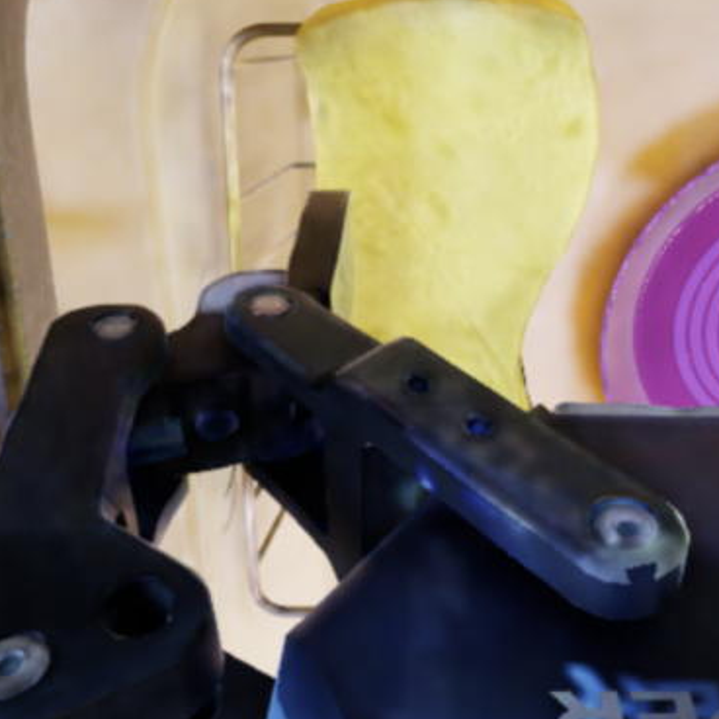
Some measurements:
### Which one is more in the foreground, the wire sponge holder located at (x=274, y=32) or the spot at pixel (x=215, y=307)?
the spot at pixel (x=215, y=307)

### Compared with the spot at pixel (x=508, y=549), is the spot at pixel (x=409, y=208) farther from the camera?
yes

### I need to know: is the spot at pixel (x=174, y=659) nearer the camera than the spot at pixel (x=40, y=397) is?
yes

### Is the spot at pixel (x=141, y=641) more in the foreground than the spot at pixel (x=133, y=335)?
yes

